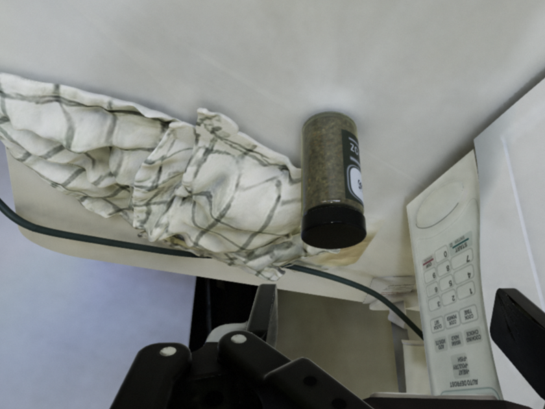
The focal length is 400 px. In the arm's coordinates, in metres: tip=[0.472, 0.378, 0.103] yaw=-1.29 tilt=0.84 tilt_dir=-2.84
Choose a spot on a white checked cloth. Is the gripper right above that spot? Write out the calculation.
White checked cloth: pixel (227, 182)
Where the gripper would land: (355, 37)
Gap right in the image ~ -0.097 m
Gap up in the image ~ -0.126 m
Image right, in the arm's axes = (cos(yaw), sin(yaw)) = (cos(-1.29), sin(-1.29)) = (0.277, -0.961)
Image up, in the arm's axes = (-sin(yaw), cos(yaw)) = (0.961, 0.277)
Move = gap right * image right + gap up * image up = -0.097 * (0.277, -0.961) + (-0.126) * (0.961, 0.277) = (-0.148, 0.058) m
New position = tip + move = (0.472, 0.378) + (-0.148, 0.058) = (0.324, 0.436) m
Distance to move = sqrt((-0.148)**2 + 0.058**2) = 0.159 m
Lined up (within 0.02 m)? 0.159 >= 0.02, so no
